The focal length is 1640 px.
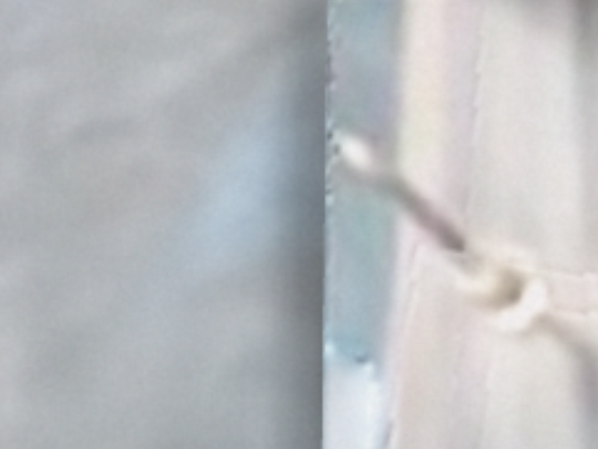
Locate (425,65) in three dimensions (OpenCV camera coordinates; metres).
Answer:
(0.014, -0.018, 0.183)

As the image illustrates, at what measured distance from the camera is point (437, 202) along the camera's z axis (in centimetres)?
17.7

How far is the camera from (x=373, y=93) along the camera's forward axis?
0.598ft

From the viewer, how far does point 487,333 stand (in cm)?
17.0

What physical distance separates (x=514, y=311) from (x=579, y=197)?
0.015 meters

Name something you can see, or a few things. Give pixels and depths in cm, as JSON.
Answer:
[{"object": "flat silvery bar", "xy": [480, 229], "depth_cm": 17.5}]

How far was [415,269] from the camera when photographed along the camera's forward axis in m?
0.174

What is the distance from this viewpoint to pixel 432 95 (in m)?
0.182

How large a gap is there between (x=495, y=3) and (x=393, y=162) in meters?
0.023

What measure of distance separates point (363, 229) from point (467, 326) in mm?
16

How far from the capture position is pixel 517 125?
0.180 meters

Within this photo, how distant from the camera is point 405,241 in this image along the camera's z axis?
17.5 centimetres

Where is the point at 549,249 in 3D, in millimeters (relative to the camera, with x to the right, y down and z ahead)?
(27, 3, 174)

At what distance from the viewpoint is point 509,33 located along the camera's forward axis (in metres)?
0.184
